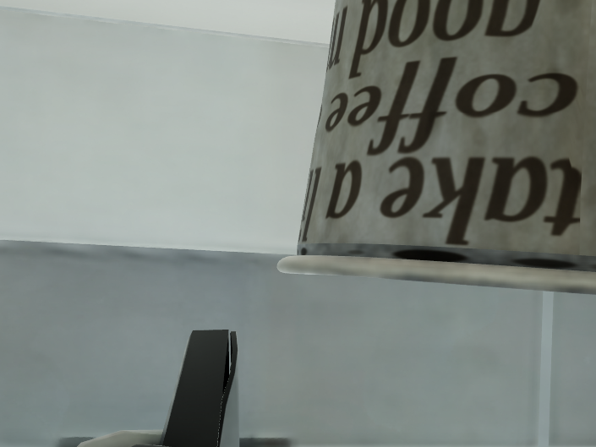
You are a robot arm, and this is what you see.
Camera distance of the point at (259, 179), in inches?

The point at (259, 179) sits about 20.1 inches away.

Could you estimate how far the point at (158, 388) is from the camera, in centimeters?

The depth is 50.0 centimeters.

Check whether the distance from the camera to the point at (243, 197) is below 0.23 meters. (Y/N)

N

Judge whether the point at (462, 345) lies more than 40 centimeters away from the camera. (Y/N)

Y

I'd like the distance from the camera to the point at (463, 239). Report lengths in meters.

Its depth is about 0.143 meters.

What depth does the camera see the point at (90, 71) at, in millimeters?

Roughly 485 millimeters from the viewpoint.

